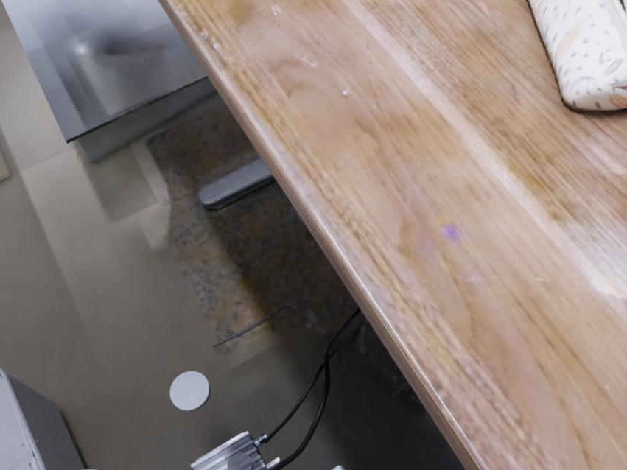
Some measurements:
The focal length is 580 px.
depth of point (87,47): 122.0 cm.
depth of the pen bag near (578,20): 36.6 cm.
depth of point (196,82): 117.0 cm.
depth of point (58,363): 119.4 cm.
